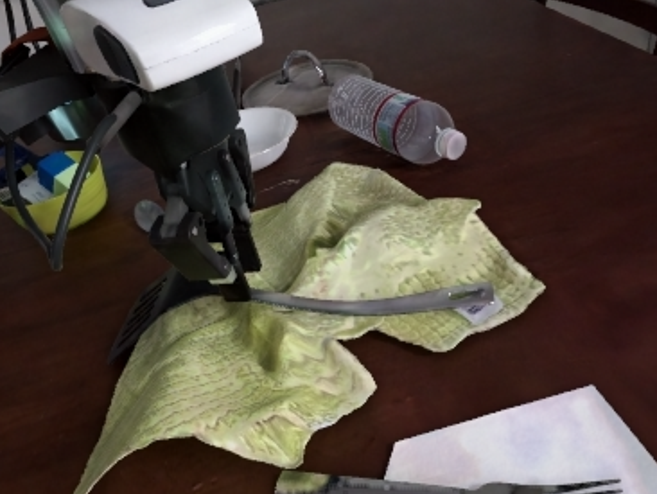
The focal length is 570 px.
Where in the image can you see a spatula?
(261, 295)

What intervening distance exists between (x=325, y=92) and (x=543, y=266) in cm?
45.7

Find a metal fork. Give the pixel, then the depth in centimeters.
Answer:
[289,484], 34.4 centimeters

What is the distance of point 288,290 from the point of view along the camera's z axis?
0.474 m

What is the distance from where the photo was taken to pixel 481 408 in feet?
1.197

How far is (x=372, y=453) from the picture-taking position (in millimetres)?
355

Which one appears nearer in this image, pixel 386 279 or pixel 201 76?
pixel 201 76

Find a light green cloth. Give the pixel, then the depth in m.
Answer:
(359,236), 0.482 m

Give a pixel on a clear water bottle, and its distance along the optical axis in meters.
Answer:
(381, 115), 0.627 meters

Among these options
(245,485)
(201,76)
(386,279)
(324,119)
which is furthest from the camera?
(324,119)

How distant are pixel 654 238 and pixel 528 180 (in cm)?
13.9

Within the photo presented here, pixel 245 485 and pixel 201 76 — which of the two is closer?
pixel 201 76

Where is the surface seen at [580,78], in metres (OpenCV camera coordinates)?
(0.320, -0.207, 0.724)

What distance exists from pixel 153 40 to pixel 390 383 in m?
0.260

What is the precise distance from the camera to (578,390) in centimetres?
35.7

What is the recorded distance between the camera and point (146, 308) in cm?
48.7

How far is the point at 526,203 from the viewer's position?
1.762ft

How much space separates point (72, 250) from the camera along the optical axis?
2.074 ft

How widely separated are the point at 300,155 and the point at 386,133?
12.8cm

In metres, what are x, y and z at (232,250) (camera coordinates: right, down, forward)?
(-0.065, 0.005, 0.398)

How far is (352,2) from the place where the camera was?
1.174 metres
